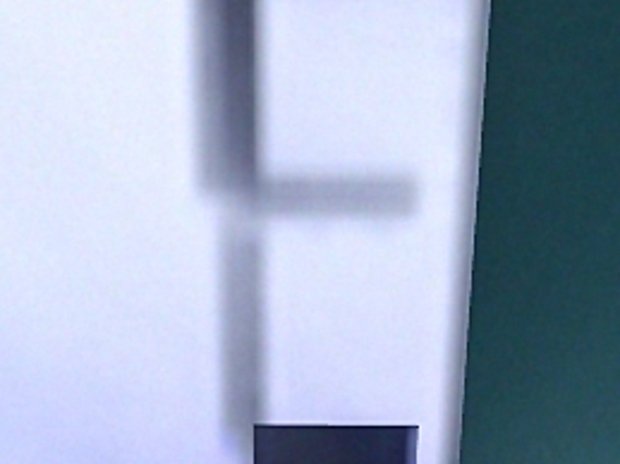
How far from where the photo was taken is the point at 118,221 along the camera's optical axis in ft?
0.307

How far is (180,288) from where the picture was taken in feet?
0.313

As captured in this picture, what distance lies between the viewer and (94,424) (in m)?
0.100

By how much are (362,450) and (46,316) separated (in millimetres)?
33

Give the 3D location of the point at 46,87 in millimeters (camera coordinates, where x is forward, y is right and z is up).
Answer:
(90, -23, 13)

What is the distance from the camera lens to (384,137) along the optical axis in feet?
0.300

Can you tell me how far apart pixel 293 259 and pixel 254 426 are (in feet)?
0.058

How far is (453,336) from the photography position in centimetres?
9.8

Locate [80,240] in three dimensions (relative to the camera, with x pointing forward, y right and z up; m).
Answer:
(0.094, -0.021, -0.001)

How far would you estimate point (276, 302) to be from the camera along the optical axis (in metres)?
0.096

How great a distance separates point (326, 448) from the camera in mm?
100

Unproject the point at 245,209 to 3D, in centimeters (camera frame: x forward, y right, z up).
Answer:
(9.3, -0.6, 0.2)

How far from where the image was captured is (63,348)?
3.82 inches

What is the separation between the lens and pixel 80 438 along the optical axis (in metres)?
0.100
